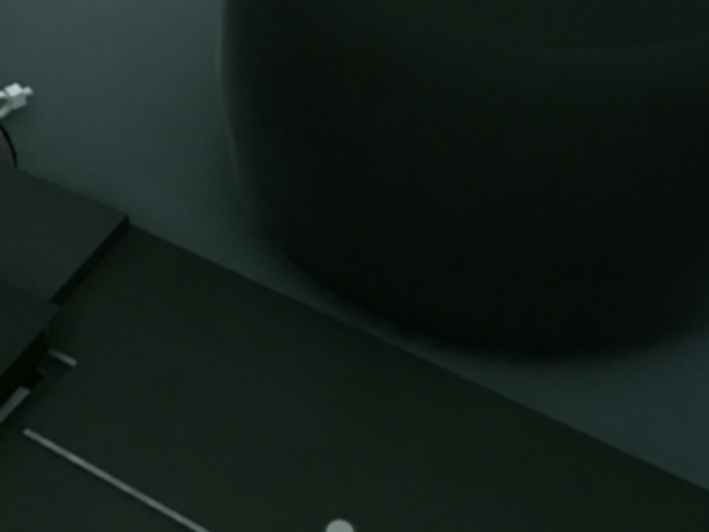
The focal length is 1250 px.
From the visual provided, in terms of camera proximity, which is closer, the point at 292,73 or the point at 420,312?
the point at 292,73

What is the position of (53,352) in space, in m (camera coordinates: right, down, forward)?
(-0.079, 0.023, 0.323)

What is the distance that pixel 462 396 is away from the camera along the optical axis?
0.314 metres

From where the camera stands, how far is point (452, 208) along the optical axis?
288mm

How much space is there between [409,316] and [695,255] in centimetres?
7.0

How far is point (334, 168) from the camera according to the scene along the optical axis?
0.975 feet

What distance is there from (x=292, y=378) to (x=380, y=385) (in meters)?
0.022

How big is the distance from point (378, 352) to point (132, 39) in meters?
0.159

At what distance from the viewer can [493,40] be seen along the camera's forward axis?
0.272 m

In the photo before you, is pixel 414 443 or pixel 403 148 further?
pixel 414 443

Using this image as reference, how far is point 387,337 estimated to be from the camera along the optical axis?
0.332 metres

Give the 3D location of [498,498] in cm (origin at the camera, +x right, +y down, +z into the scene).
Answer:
(3.3, 5.4, 29.4)

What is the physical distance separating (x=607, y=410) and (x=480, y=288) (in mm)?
48

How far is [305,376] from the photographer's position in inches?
12.43

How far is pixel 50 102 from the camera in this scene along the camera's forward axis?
393mm

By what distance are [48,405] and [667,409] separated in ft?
0.505

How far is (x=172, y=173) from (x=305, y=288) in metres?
0.061

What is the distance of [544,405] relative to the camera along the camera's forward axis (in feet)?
1.046

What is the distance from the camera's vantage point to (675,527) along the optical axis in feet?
0.954

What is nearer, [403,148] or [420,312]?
[403,148]

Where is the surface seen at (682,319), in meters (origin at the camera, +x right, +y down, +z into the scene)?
(0.083, 0.014, 0.326)
